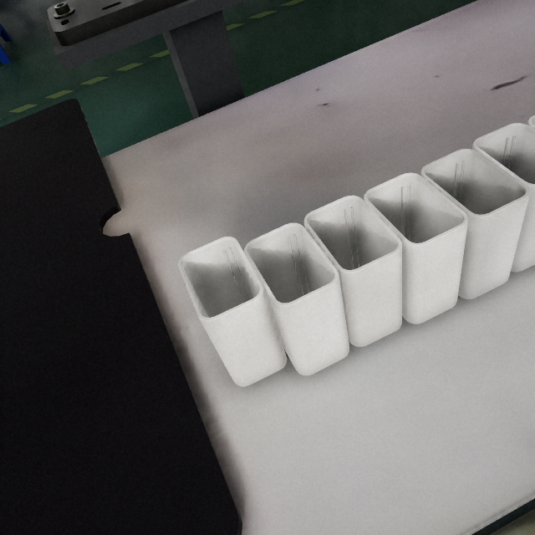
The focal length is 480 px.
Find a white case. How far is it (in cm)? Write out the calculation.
Location: (499, 200)
Opposite edges: (464, 148), (506, 281)
Size in the image = √((506 - 464)² + (281 - 148)²) = 139 px
True size ≈ 5.8 cm
Distance = focal length × true size / size in the image = 480 × 5.8 / 139 = 20.0 cm
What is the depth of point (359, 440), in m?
0.174
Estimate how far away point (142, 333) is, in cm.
22.2
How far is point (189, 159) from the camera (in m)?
0.318
